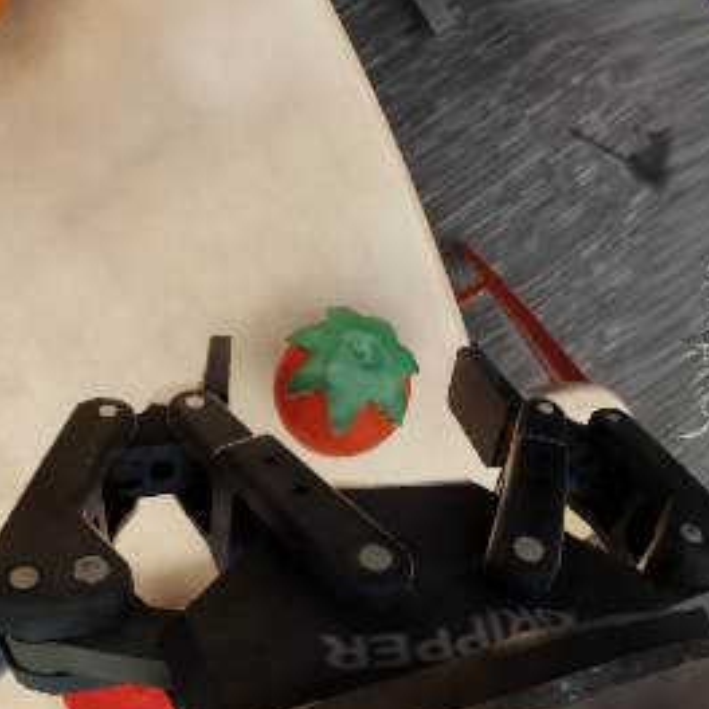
- Compare the depth of the point at (x=218, y=60) and the point at (x=645, y=205). Which is farther?
= point at (x=645, y=205)
- please estimate depth for the point at (x=243, y=1)
[inches] Roughly is fine. Just the number.
= 5
- Range to the point at (x=138, y=4), in inches? Roughly is fine. Just the number.
= 5
- Would the point at (x=269, y=304) be more than 5.4 inches from the camera in this shot? Answer yes or no.
= yes
- I'd like the distance from the camera to the point at (x=41, y=92). [inches] Roughly is fine. Just the number.
= 5
- what's the real distance the point at (x=645, y=205) to the point at (x=218, y=60)
[inches] Roughly is fine. Just the number.
= 58
- If you measured straight from the point at (x=269, y=304) to the point at (x=243, y=1) with a ruler, what would you get, in inches? Roughly is fine. Just the number.
= 4
- Report the point-to-point distance between the point at (x=151, y=651) and the point at (x=138, y=4). [inches] Roughly is fine. Just the number.
= 6
